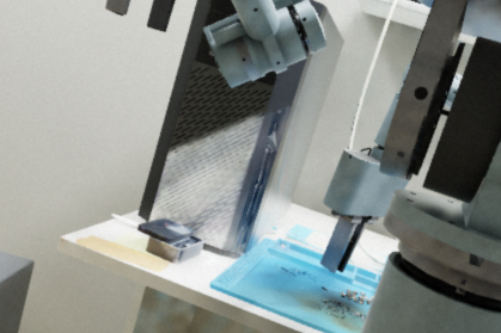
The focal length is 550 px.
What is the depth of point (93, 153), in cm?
152.2
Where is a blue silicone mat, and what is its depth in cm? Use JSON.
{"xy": [292, 301], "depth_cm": 78.2}
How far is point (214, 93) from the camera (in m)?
0.840
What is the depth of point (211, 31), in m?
0.717
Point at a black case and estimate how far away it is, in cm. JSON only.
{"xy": [163, 245], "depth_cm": 78.4}
